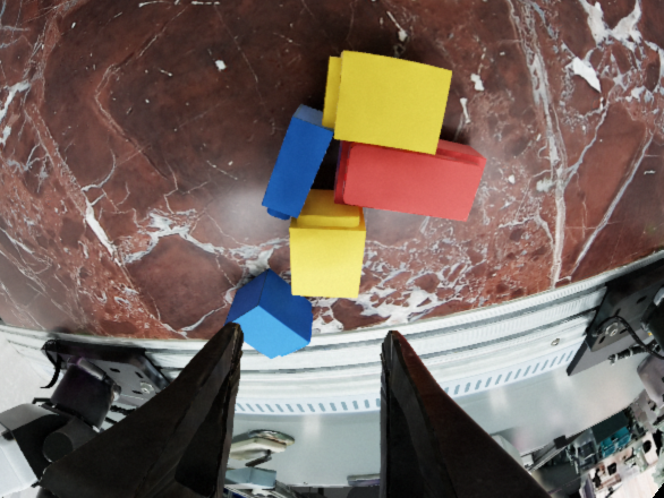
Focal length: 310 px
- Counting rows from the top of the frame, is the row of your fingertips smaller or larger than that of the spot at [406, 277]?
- Larger.
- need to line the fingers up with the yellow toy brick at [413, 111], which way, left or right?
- Right.
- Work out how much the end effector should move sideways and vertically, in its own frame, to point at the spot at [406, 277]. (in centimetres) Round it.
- Right 5 centimetres, down 3 centimetres.
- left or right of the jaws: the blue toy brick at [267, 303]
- Left.
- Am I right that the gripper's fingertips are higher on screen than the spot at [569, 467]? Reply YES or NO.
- YES.
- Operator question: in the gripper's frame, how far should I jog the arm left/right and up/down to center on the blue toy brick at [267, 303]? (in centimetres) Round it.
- Left 3 centimetres, down 3 centimetres.
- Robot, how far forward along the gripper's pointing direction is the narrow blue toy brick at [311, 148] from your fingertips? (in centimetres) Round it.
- 4 centimetres.
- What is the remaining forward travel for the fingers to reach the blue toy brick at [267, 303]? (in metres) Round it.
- 0.05 metres.
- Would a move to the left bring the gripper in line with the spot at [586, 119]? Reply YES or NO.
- NO.
